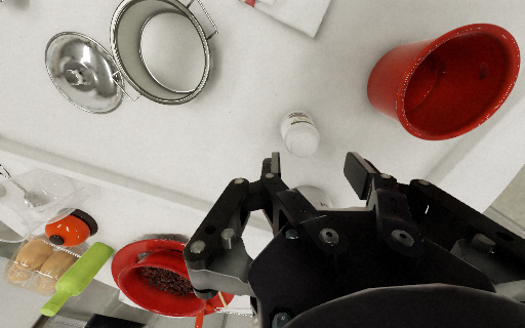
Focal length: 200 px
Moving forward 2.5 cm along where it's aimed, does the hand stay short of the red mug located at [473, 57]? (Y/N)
Y

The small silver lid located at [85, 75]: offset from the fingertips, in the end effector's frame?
left 25.5 cm, then up 6.1 cm, then forward 9.6 cm

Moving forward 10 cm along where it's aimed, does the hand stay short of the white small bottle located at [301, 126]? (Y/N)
N

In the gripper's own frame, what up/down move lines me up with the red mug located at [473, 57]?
up 7.8 cm

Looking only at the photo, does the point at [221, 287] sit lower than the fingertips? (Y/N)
Y

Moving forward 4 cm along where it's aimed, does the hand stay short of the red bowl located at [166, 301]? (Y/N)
Y

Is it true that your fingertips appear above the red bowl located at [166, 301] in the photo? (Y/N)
Y

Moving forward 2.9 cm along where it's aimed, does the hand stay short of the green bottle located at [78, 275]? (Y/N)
Y

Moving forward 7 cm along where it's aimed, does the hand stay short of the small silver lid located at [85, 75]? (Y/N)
Y

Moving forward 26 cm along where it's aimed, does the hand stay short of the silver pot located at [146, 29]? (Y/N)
N

